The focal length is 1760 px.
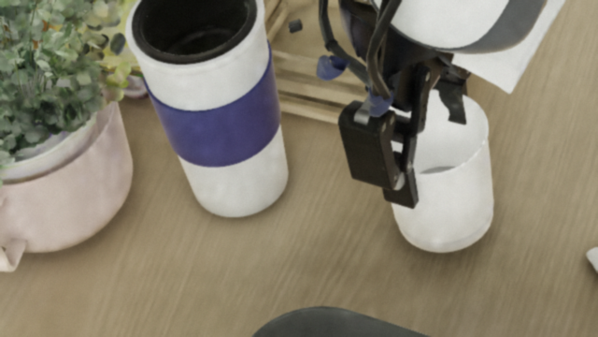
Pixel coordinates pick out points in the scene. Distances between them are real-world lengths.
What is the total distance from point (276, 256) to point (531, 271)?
0.564 feet

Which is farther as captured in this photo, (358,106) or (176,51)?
(176,51)

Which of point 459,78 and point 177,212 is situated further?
point 177,212

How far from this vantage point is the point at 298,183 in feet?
4.018

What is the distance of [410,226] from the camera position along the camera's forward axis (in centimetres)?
113.4

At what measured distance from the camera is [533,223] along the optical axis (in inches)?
45.95

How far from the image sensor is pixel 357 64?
0.968 meters

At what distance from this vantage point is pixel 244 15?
1.140 meters

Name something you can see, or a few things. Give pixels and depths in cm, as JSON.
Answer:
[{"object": "white tumbler", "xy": [187, 50], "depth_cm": 117.5}]

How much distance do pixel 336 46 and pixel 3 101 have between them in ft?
0.861

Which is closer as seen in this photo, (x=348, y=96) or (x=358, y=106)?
(x=358, y=106)

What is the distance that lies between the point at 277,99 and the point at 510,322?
212mm

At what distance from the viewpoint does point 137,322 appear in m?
1.167

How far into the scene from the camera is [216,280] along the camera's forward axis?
1180 millimetres

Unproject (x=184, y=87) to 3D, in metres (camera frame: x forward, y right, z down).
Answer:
(1.104, -0.072, -0.051)

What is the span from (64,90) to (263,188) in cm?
15.6

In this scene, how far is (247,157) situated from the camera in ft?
3.813

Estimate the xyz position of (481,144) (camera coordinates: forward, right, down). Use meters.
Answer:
(1.090, 0.113, -0.015)
